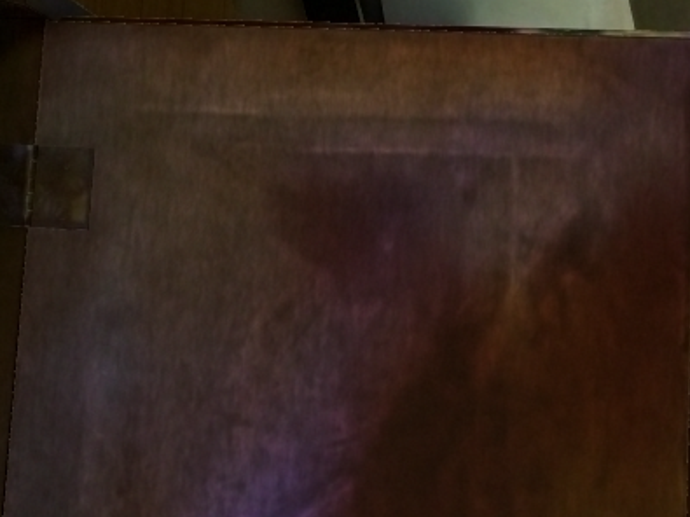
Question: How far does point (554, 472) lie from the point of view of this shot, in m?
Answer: 0.491 meters

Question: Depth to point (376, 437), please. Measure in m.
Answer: 0.505 meters

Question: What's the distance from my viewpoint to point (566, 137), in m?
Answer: 0.501 meters

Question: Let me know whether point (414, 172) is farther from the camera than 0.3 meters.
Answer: Yes

